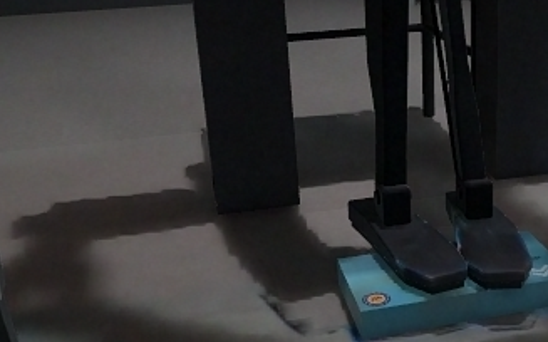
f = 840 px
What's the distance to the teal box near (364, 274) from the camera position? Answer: roughly 3.6 feet
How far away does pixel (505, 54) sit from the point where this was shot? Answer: roughly 4.6 feet
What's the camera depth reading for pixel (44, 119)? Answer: roughly 7.0 feet
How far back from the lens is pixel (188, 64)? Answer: roughly 8.7 feet
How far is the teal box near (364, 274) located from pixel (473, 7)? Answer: roughly 2.1 feet
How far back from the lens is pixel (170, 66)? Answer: roughly 8.6 feet
